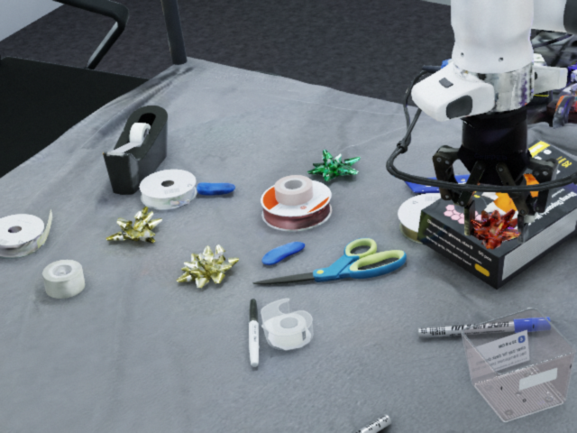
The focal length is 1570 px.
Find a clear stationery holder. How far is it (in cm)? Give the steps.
Position in the image: (534, 352)
Opposite edges: (470, 379), (574, 346)
Apparent size = sqrt((574 - 470)^2 + (379 - 346)^2) = 109 px
Physical size ≈ 13.1 cm
Distance = focal length * physical size / apparent size = 1570 * 13.1 / 109 = 188.7 cm
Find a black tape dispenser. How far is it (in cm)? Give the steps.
Position in the image: (122, 166)
Opposite edges: (120, 136), (159, 165)
Apparent size = sqrt((159 - 120)^2 + (165 - 136)^2) = 49 px
Physical size ≈ 7.3 cm
Distance = focal length * physical size / apparent size = 1570 * 7.3 / 49 = 233.9 cm
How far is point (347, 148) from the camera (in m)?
2.339
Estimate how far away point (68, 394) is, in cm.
189.3
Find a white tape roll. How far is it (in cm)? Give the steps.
Position in the image: (69, 283)
Opposite edges: (44, 282), (82, 275)
Apparent size = sqrt((82 - 44)^2 + (282 - 275)^2) = 39 px
Physical size ≈ 5.1 cm
Distance = focal length * physical size / apparent size = 1570 * 5.1 / 39 = 205.3 cm
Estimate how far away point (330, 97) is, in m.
2.497
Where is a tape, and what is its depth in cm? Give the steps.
Position in the image: (135, 131)
Opposite edges: (132, 142), (143, 123)
Apparent size = sqrt((143 - 132)^2 + (142 - 123)^2) = 22 px
Physical size ≈ 3.3 cm
Distance = focal length * physical size / apparent size = 1570 * 3.3 / 22 = 235.5 cm
